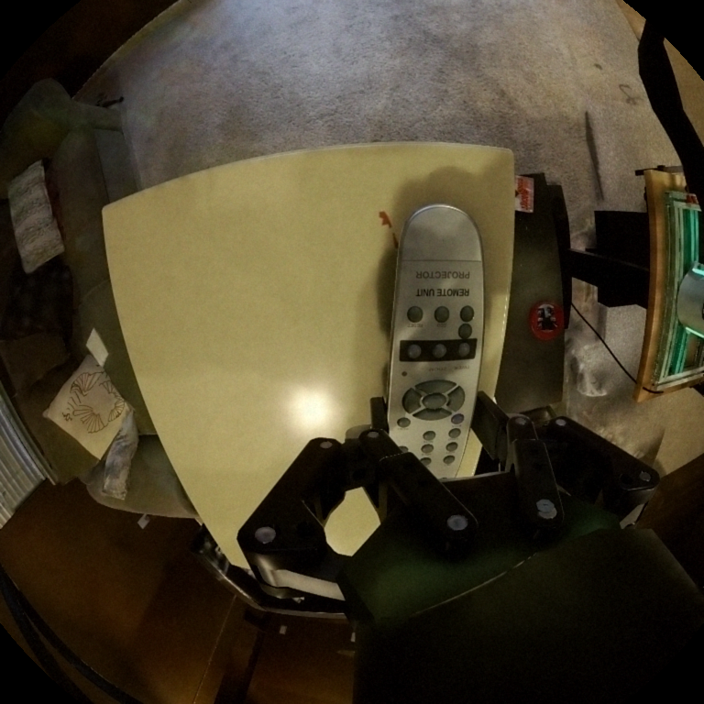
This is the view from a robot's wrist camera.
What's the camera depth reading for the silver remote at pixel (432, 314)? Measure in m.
0.123 meters
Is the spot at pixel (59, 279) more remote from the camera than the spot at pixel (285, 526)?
yes
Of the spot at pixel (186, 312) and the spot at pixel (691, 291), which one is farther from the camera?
the spot at pixel (691, 291)
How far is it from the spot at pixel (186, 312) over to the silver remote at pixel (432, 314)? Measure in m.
0.144 meters
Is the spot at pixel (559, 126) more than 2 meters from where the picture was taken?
no
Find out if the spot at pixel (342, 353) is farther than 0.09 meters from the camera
yes
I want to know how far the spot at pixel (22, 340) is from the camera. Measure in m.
0.877 meters
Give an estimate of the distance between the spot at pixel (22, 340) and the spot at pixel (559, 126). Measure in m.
2.692 meters
